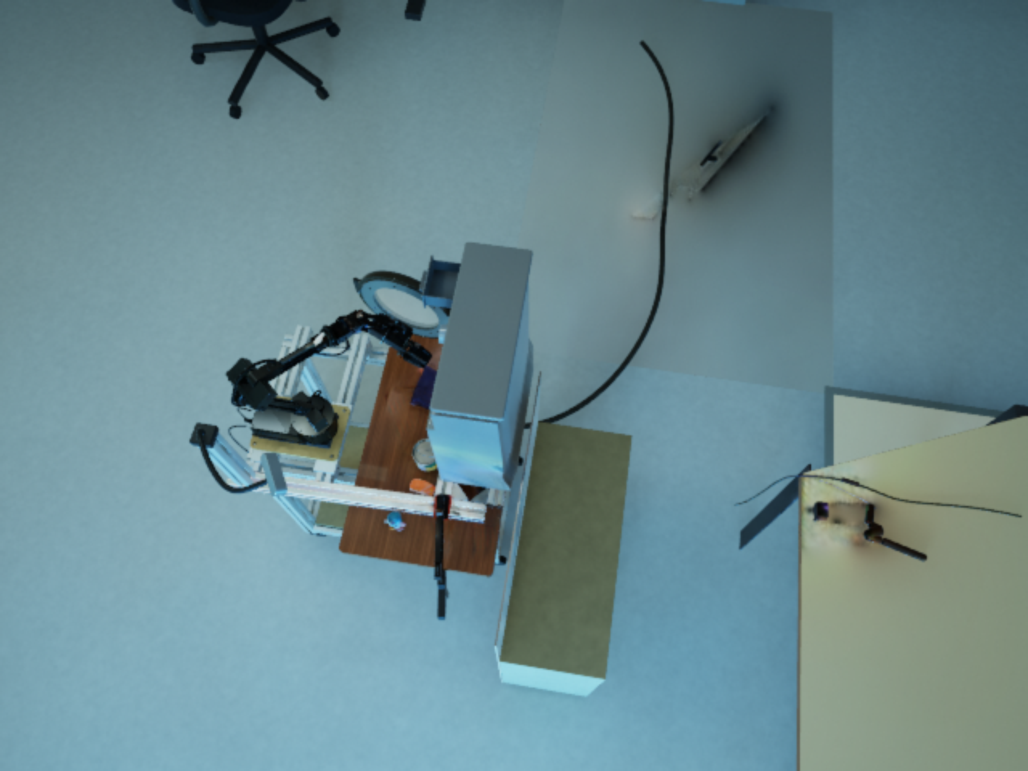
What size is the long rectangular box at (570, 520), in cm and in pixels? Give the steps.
Physical size ≈ 72.2 cm
Edge pixels: (545, 689), (585, 429)
Apparent size = √((585 − 545)² + (689 − 429)²) = 263 px
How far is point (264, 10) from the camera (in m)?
3.00
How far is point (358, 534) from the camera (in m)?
1.93
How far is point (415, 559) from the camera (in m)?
1.90
